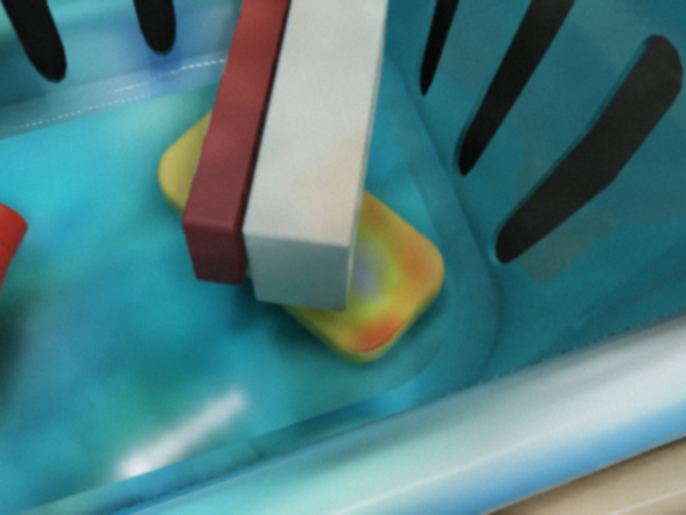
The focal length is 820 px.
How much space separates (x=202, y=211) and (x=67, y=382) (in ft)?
0.21

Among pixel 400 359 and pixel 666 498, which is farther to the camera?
pixel 400 359

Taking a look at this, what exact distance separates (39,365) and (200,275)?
0.05 m

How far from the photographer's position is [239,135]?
6.78 inches

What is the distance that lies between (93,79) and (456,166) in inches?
4.06

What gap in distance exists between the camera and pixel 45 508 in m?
0.18

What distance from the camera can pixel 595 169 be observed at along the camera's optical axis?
0.23 meters

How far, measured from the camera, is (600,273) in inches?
5.95

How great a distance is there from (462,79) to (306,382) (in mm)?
82

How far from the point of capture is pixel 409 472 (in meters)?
0.06

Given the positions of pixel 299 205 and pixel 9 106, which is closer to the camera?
pixel 299 205

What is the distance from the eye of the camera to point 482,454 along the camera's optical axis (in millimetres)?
62

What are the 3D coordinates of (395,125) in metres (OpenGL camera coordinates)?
(0.014, 0.037, -0.227)

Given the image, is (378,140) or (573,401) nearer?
(573,401)

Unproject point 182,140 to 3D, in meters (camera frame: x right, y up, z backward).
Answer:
(-0.042, 0.030, -0.212)

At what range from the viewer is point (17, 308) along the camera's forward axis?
202 millimetres

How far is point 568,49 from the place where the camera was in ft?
0.52
